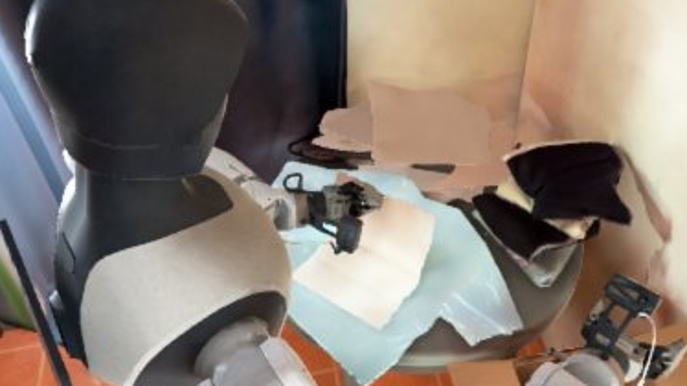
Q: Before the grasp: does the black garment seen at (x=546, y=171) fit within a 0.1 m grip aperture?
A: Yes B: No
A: B: No
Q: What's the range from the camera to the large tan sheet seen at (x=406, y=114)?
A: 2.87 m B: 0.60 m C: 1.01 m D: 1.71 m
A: D: 1.71 m
